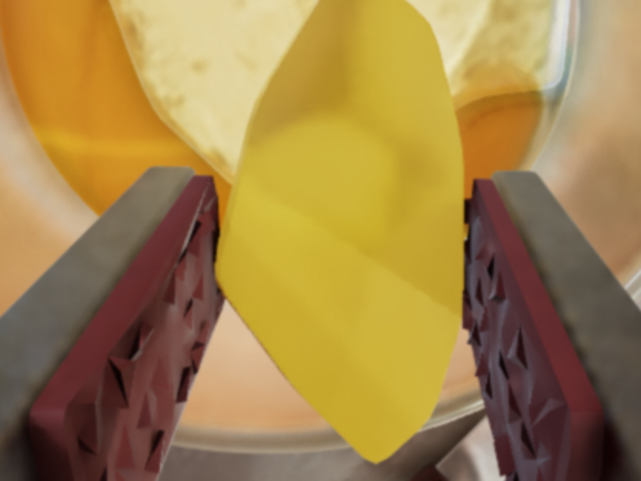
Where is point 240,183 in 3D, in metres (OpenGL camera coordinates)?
(-0.008, 0.006, -0.068)

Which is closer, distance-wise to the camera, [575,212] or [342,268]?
[342,268]

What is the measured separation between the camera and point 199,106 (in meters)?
0.18

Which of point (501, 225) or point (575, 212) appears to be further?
point (575, 212)

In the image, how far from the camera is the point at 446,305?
7.5cm

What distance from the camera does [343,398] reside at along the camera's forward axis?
0.08m

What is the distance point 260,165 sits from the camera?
0.07 m

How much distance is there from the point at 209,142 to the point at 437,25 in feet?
0.24

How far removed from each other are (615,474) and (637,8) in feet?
0.60

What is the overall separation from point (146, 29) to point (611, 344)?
16.8 cm

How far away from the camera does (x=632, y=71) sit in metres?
0.18

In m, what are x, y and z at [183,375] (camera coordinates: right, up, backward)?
(-0.013, -0.012, -0.062)

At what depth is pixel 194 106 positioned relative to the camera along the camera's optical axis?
18.4 centimetres

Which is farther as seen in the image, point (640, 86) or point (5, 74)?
point (5, 74)

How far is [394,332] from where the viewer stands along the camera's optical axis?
7.6cm

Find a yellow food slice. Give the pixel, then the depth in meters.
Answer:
(337, 168), 0.067 meters

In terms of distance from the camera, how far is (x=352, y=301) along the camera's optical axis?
7.5 centimetres

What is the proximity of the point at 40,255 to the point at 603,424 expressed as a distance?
0.18 metres
